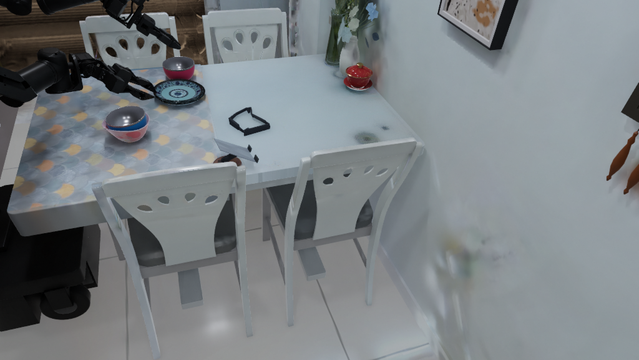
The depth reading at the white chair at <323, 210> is five feet.
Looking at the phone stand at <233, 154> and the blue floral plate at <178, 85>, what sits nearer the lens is the phone stand.
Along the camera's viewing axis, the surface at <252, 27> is seven feet out.
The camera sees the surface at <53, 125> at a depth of five feet.
